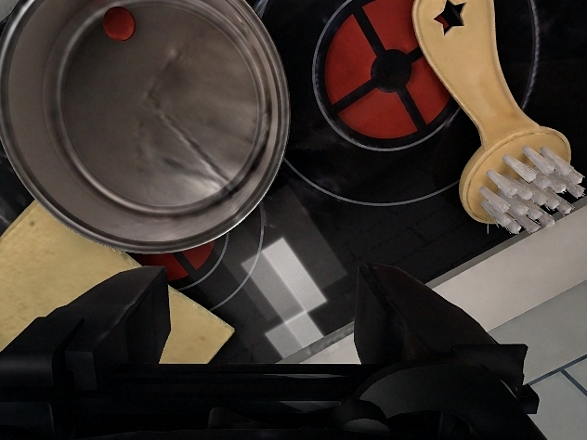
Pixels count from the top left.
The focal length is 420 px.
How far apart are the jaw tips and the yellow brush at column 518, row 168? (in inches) 4.0 inches
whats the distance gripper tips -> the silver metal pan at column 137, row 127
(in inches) 3.5 inches
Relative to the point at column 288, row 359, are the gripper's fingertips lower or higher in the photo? higher
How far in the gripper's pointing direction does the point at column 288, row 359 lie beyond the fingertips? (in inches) 2.6 inches
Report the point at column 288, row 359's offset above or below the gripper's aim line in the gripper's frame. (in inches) 2.6 inches down
